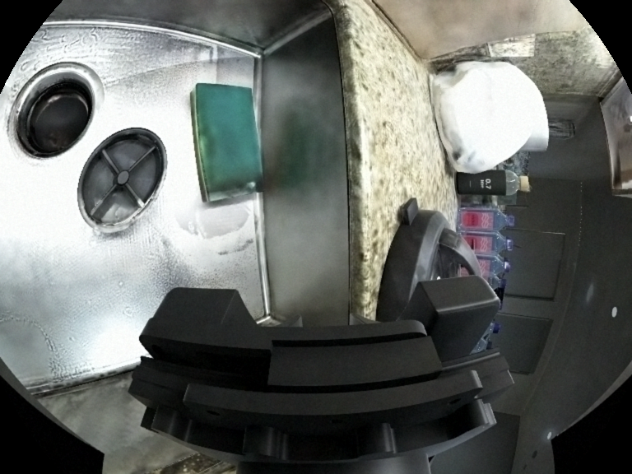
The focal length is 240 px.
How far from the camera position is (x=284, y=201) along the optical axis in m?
0.27

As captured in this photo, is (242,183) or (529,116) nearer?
(242,183)

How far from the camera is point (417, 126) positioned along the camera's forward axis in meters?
0.31

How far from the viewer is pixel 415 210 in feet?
0.87

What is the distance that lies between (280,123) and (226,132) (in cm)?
6.7

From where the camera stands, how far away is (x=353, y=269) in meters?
0.22

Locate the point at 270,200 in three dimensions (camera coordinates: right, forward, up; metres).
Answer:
(-0.056, 0.287, 0.045)

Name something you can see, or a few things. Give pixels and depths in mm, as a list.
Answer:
- white plastic bag (494, 113): 306 mm
- water bottle (468, 216): 576 mm
- black bottle (504, 188): 498 mm
- dark gray sink stopper (111, 206): 161 mm

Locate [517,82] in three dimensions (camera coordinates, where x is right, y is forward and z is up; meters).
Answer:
(0.370, 0.261, 0.284)

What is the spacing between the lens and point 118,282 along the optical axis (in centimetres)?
17.6

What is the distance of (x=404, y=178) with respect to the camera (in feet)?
0.89

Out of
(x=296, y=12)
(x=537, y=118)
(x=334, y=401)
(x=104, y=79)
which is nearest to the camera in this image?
(x=334, y=401)

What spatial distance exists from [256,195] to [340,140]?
133 millimetres

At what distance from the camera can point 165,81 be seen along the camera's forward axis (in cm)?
18.8

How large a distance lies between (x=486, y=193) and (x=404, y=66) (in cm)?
46.0

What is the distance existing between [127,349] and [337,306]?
0.23 metres

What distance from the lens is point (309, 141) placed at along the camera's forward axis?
24.1 cm
